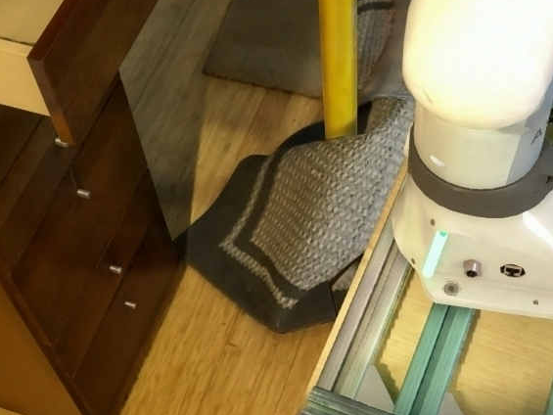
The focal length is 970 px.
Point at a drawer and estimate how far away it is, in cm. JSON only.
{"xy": [133, 298], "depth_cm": 172.8}
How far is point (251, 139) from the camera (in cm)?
215.2
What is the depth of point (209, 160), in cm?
212.5
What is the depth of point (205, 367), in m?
1.850
